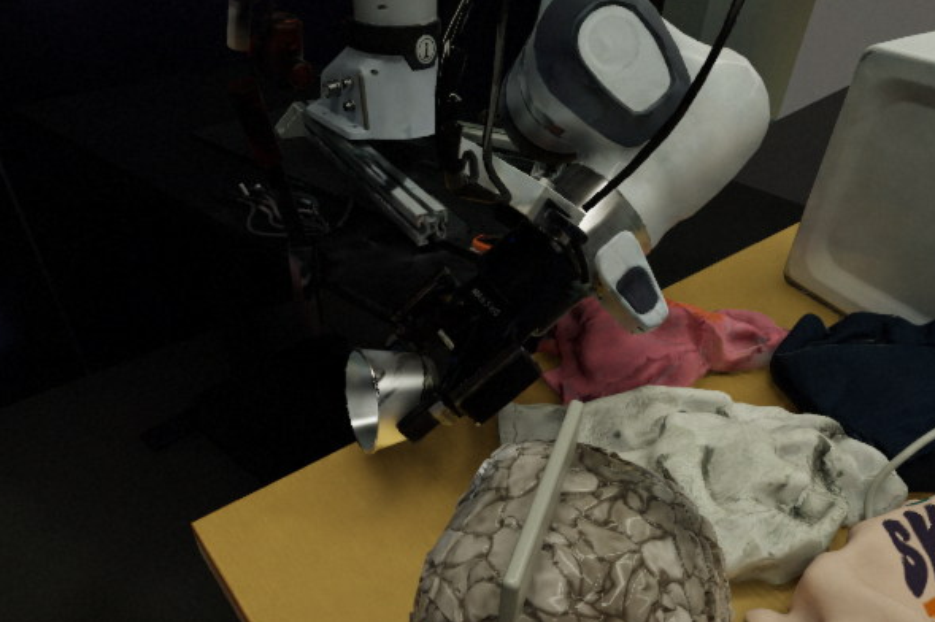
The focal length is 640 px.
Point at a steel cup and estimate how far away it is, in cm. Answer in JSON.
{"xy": [378, 375], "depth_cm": 44.6}
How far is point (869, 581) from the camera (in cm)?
41.1
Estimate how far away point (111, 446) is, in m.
1.558
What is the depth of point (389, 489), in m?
0.517
